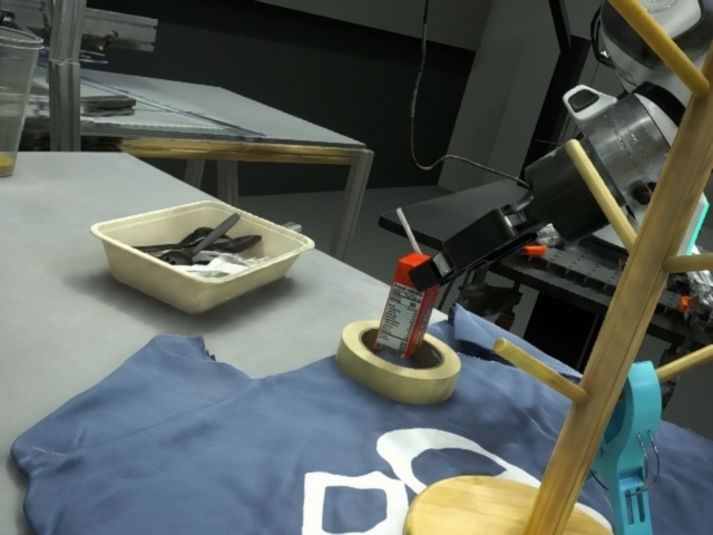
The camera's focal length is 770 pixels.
Query: Along the viewing direction, how far away is the wooden mug tree seen at (500, 516)? Reply in plain English.
Result: The camera is 51.8 cm from the wooden mug tree seen at (500, 516).
Query: Along the viewing direction, how far away is the black plastic fork seen at (184, 259)? Reply in plain English.
Result: The camera is 76.5 cm from the black plastic fork seen at (184, 259).
Query: Along the viewing direction, how far away is the beige masking tape roll seen at (359, 347)? Reply in plain English.
Result: The camera is 68.4 cm from the beige masking tape roll seen at (359, 347).
Query: Along the viewing direction, how far away is the red drink carton seen at (414, 307)? Reply in plain English.
Result: The camera is 67.1 cm from the red drink carton seen at (414, 307).
Query: Along the viewing direction, how far away is pixel (637, 503)? Reply in plain English.
Result: The camera is 47.7 cm from pixel (637, 503).
Query: Along the viewing direction, how far away is pixel (237, 107)? Reply in plain English.
Result: The camera is 201.5 cm from pixel (237, 107).
Query: Not the pixel distance, the real one: how far is the black plastic fork seen at (184, 259) from the wooden mug tree seen at (500, 516)? Reply in plain English.
Result: I get 40.4 cm.
Query: How far is pixel (446, 492) from me, looking through this camera? Reply in plain English.
Result: The depth is 52.8 cm.
